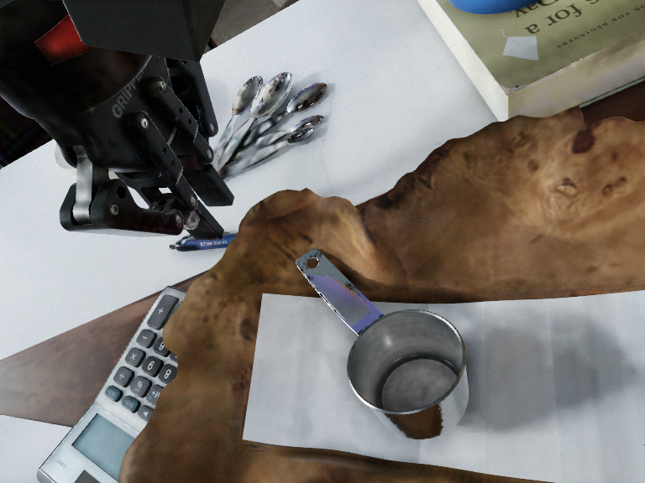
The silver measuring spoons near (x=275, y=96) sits 40.5 cm from the camera.
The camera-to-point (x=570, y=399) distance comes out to 19.2 cm.
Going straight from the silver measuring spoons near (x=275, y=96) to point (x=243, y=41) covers 12.5 cm.
